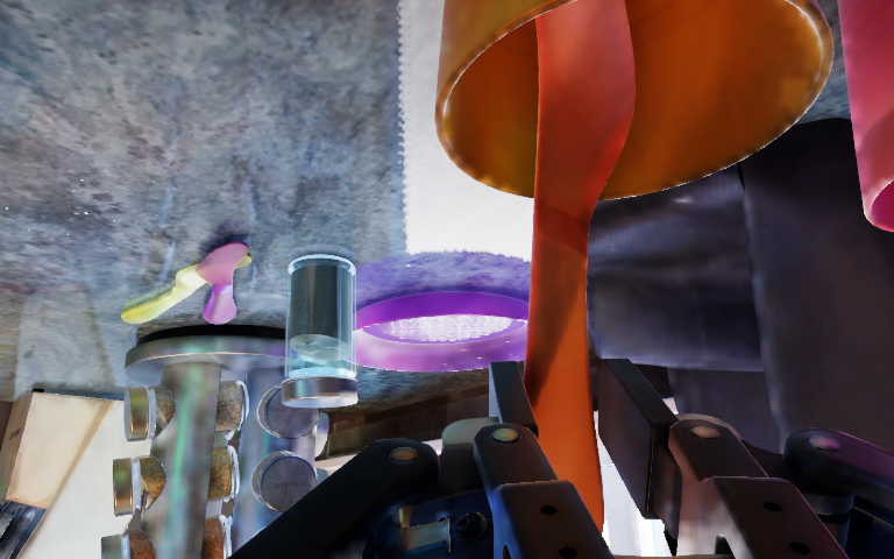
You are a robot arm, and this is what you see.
Prompt: Left or right of the gripper: the purple plastic knife near (214,310)? Use a full sentence.
Response: To reach the purple plastic knife near (214,310), the hand has to go left.

Prompt: If we only count the gripper's forward direction, how far is the plastic knife near (193,282) from the fingertips? Report lengths in m. Use a full sentence.
Response: Depth-wise, along the approach, the plastic knife near (193,282) lies in front of the fingers by 0.288 metres.

Prompt: Looking at the image, is the plastic knife near (193,282) situated on the gripper's left or right? Use a full sentence.
Response: Relative to my fingers, the plastic knife near (193,282) is on my left.

Prompt: How far in front of the end effector tip, along its axis, is the purple plastic knife near (214,310)? Report lengths in m. Use a full sentence.
Response: In the pointing direction, the distance still to close between the jaws and the purple plastic knife near (214,310) is 0.318 metres.

